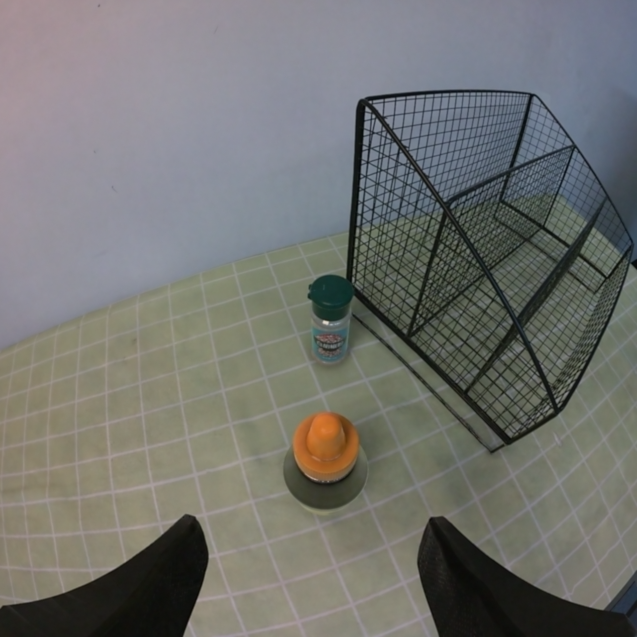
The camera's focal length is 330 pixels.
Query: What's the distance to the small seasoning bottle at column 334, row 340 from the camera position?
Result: 0.296 metres
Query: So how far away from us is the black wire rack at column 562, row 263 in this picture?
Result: 0.211 metres
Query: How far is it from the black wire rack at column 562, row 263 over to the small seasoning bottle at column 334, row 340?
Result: 0.213 metres
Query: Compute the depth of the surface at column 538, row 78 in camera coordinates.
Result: 0.337 metres
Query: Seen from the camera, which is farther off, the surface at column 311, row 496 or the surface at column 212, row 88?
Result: The surface at column 212, row 88
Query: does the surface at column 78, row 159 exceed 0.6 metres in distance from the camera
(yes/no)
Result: No
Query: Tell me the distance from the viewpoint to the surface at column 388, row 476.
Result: 0.265 metres
